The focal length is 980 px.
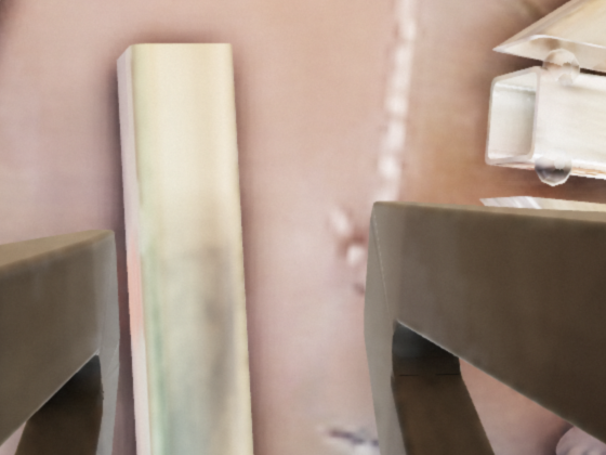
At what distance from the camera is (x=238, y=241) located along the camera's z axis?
0.367 ft

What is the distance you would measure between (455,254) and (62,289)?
26 millimetres

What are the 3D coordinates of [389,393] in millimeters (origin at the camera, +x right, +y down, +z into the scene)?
(7, 14, 85)

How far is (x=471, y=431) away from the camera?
0.266 ft

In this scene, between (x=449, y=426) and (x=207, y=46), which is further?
(x=207, y=46)

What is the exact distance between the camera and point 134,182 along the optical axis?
0.110 meters

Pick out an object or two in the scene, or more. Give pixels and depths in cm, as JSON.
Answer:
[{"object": "bar", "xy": [181, 451], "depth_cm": 10.9}]

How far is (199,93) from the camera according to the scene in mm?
110

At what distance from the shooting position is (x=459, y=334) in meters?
0.065

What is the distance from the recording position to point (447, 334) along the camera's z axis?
0.221 ft

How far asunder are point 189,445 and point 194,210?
0.087ft

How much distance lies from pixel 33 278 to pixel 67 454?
0.028 meters

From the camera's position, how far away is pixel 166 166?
109 millimetres

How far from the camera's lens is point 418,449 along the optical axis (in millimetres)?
79

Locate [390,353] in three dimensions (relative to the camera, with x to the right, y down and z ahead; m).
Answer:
(0.007, 0.011, 0.085)

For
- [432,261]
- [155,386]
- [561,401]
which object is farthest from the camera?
[155,386]

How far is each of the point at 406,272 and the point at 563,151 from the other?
5.5 centimetres
